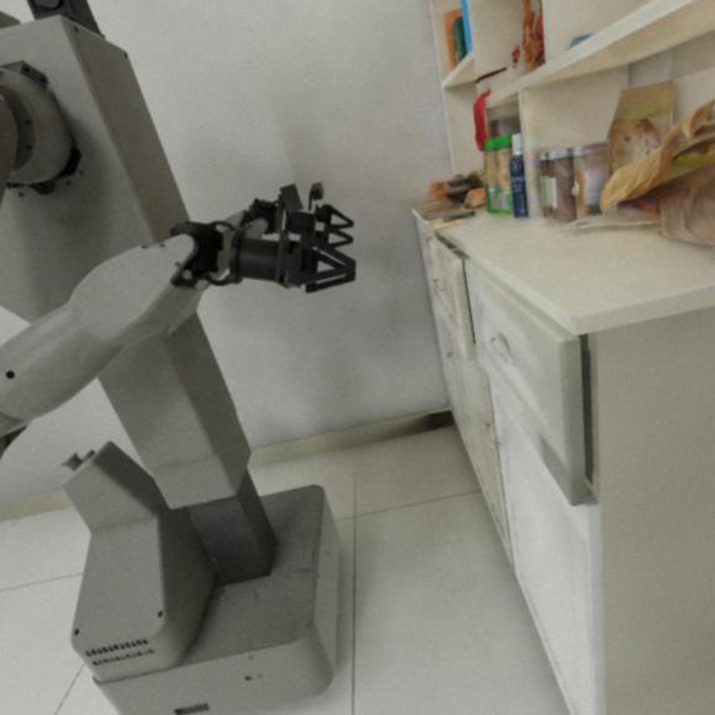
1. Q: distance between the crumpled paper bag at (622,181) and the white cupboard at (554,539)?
54.8 cm
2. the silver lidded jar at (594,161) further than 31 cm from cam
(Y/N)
Y
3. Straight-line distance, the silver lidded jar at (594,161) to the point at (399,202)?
93.1 cm
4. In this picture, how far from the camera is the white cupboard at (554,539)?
64.0 cm
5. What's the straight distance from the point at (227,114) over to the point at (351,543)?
148.4 cm
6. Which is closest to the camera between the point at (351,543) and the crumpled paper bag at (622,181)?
the crumpled paper bag at (622,181)
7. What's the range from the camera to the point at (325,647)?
100.6 cm
